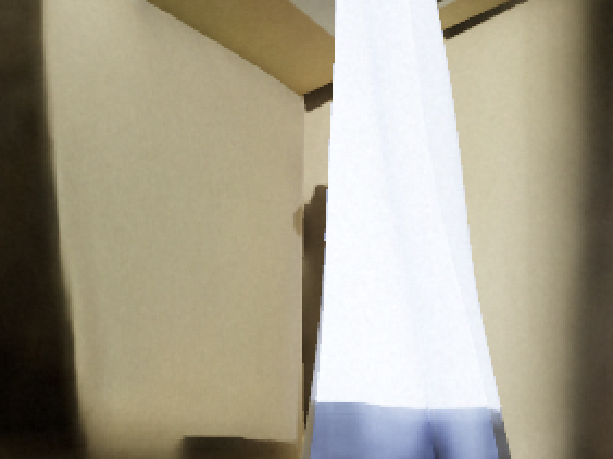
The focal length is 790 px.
### What distance is pixel x=14, y=429 from the camera at?
[1] 57.3 cm [2] 28.4 cm
2

### What distance is pixel x=3, y=77 from the camera at?
[1] 60.3 cm [2] 30.5 cm [3] 42.9 cm [4] 84.7 cm
2

### What distance is pixel x=561, y=16 from the camera at?
[1] 97.1 cm [2] 203.4 cm [3] 22.2 cm [4] 46.4 cm
4

